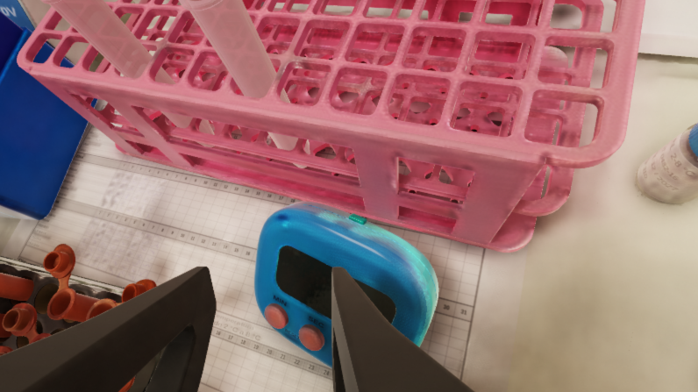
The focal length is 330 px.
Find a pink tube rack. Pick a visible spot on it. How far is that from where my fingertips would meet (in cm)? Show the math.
Where the fingertips would meet: at (271, 286), depth ≈ 8.7 cm
Pink tube rack: at (494, 55), depth ≈ 17.2 cm
Forward = object depth − fingertip depth = 17.2 − 8.7 = 8.5 cm
Right of the fingertips ≈ 10.2 cm
Down from the fingertips ≈ -10.6 cm
Distance = √(forward² + right² + down²) = √(8.5² + 10.2² + (-10.6)²) = 17.0 cm
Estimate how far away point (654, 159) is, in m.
0.130
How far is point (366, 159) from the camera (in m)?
0.115
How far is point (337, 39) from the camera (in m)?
0.200
